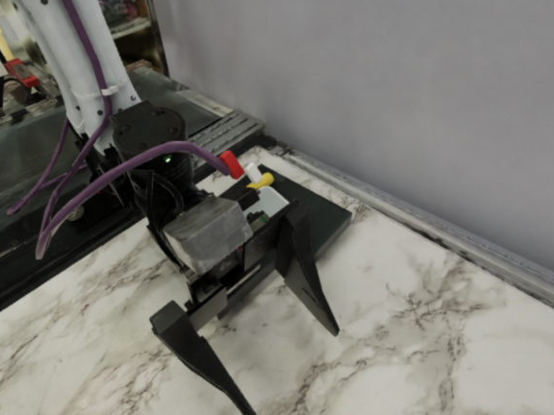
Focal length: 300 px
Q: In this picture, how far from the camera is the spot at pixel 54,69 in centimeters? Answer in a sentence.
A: The distance from the camera to the spot at pixel 54,69 is 27.5cm.
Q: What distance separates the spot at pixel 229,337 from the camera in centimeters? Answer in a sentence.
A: The scene depth at the spot at pixel 229,337 is 34.2cm.
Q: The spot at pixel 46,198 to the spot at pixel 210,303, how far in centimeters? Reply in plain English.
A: Straight-line distance, the spot at pixel 46,198 to the spot at pixel 210,303: 42.1cm.
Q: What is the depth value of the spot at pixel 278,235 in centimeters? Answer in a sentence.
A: Looking through the camera, the spot at pixel 278,235 is about 27.1cm away.
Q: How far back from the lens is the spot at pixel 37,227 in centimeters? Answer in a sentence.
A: The camera is separated from the spot at pixel 37,227 by 43.4cm.
